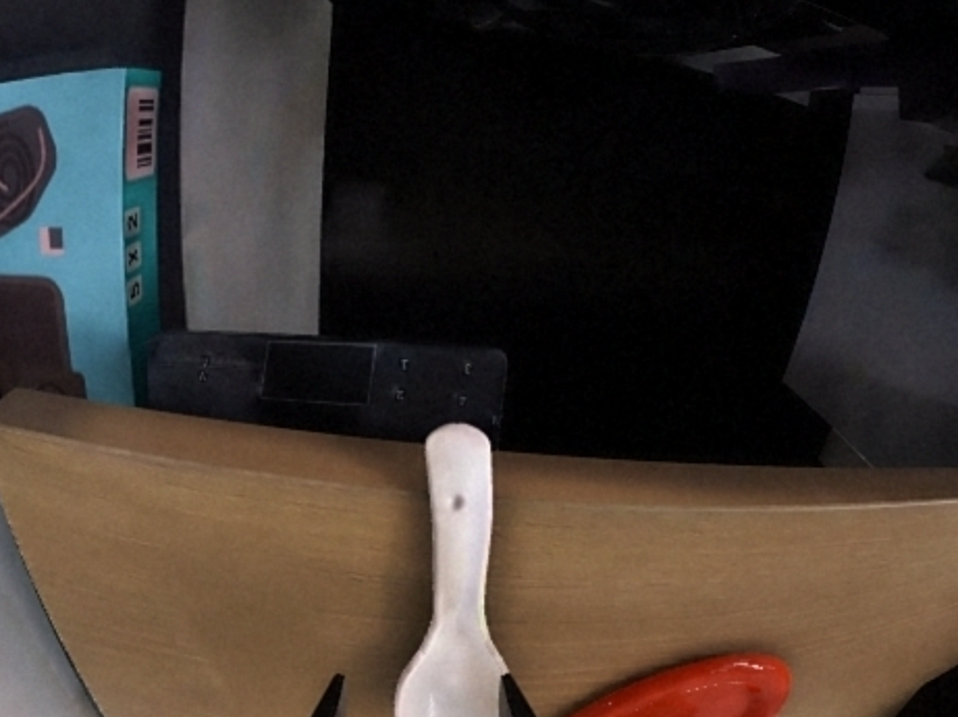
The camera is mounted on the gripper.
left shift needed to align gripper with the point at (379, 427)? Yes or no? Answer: Yes.
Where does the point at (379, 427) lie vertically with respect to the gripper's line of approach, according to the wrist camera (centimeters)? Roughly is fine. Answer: 7 cm up.
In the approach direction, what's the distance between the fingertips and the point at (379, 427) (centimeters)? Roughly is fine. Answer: 6 cm.
